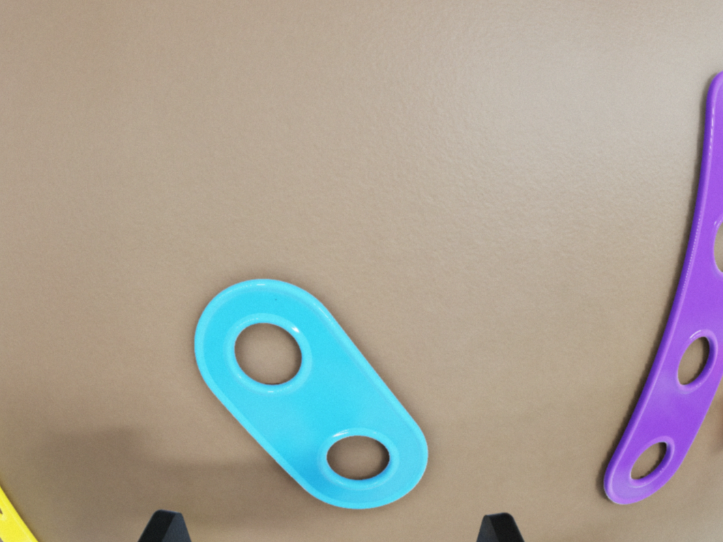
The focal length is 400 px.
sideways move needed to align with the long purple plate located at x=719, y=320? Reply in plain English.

16.4 cm right to line up with the long purple plate located at x=719, y=320.

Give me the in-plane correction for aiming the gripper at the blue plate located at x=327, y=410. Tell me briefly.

Slide 0.3 cm left and 0.7 cm up.

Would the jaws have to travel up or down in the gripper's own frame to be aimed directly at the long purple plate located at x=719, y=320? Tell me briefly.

It's up.

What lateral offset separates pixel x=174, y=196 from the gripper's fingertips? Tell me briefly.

Probably 5.3 cm left.

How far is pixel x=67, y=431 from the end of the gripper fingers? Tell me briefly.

Distance is 14.2 cm.

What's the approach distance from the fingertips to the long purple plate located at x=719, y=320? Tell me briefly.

Around 4.2 cm forward.

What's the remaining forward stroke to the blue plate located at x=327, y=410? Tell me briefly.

Roughly 4.8 cm ahead of the tips.

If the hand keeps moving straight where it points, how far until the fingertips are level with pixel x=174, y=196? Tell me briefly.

5.3 cm or so.

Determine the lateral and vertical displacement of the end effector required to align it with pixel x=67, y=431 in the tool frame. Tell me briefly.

The gripper should go 12.9 cm left and 2.2 cm down.

